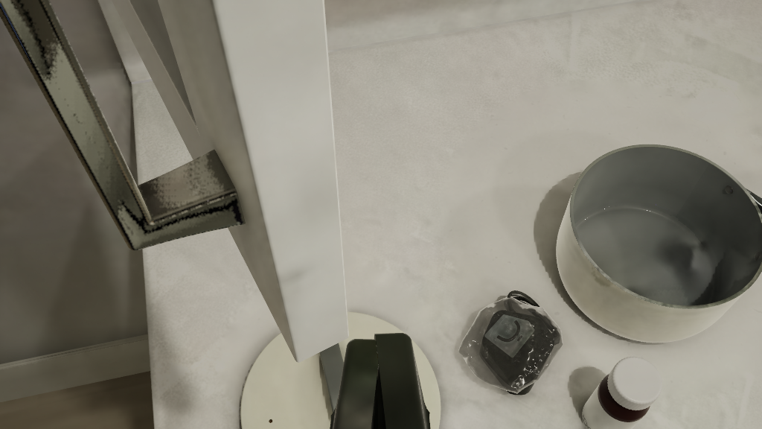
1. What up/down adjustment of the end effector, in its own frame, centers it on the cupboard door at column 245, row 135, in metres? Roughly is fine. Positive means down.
-0.05
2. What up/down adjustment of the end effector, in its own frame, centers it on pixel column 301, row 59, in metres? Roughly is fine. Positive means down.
-0.07
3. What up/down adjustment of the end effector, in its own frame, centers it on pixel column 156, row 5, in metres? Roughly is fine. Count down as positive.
-0.05
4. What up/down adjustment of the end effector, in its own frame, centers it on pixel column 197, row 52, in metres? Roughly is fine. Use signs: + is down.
-0.06
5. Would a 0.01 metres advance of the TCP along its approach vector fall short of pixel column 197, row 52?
Yes
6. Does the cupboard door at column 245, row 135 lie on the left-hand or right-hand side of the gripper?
left
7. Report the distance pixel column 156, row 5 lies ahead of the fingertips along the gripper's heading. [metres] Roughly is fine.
0.13
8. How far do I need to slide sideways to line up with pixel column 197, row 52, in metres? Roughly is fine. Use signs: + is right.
-0.04
